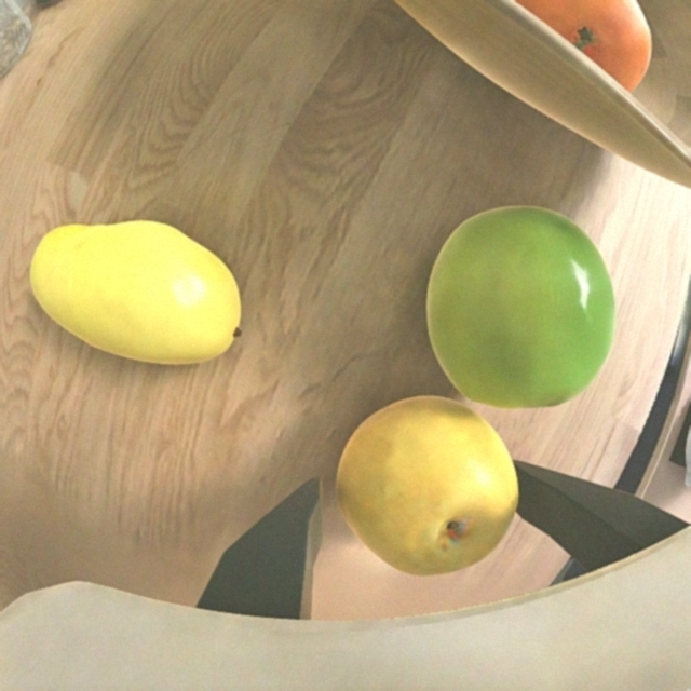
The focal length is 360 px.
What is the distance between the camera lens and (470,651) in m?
0.04

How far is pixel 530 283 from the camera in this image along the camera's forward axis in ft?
0.32

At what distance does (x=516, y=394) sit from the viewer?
0.361 ft

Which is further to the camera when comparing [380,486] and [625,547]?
[380,486]

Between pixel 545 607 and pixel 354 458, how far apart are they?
0.318 ft

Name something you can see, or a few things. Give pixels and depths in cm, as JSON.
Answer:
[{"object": "yellow round fruit", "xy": [447, 510], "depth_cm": 10.8}, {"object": "green apple", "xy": [558, 306], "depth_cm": 9.6}, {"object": "yellow mango", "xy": [93, 295], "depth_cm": 11.4}]

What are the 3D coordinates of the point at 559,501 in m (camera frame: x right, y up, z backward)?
(0.075, -0.055, -0.102)

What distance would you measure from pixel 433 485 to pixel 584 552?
0.187ft

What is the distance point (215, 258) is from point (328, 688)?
0.473 ft

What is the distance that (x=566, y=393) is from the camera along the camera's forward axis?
0.348 feet

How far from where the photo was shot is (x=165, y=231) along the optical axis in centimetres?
12.7

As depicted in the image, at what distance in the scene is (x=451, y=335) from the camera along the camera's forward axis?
12.2cm

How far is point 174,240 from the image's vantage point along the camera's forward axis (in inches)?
4.94

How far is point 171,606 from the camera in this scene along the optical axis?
0.05 meters

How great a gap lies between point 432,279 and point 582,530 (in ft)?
0.35

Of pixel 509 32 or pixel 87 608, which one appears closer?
pixel 87 608

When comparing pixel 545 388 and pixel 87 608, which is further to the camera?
pixel 545 388

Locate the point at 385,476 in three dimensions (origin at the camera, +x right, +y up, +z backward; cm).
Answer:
(1.4, -4.5, -11.6)
